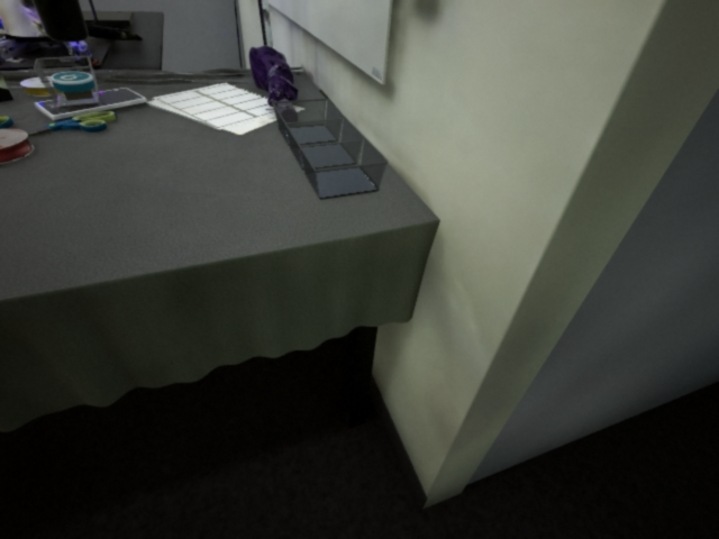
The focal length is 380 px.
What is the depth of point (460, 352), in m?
0.601
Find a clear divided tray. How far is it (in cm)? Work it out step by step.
Location: (348, 164)
Edge pixels: (297, 162), (357, 128)
Size in pixels = √((357 − 297)² + (162 − 128)²) = 69 px
Actual size ≈ 12.9 cm
Distance from the camera = focal length × actual size ÷ size in pixels = 380 × 12.9 ÷ 69 = 71.0 cm
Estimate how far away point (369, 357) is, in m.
0.866
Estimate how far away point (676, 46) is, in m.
0.286
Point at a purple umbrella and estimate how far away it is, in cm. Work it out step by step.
Location: (264, 64)
Edge pixels: (252, 80), (290, 68)
Size in pixels = √((290 − 252)² + (80 − 68)²) = 40 px
Actual size ≈ 10.8 cm
Distance from the camera = focal length × actual size ÷ size in pixels = 380 × 10.8 ÷ 40 = 102.6 cm
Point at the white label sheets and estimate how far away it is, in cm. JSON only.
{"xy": [224, 113], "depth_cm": 87.0}
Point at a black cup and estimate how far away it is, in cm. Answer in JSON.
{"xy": [64, 24], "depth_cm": 79.6}
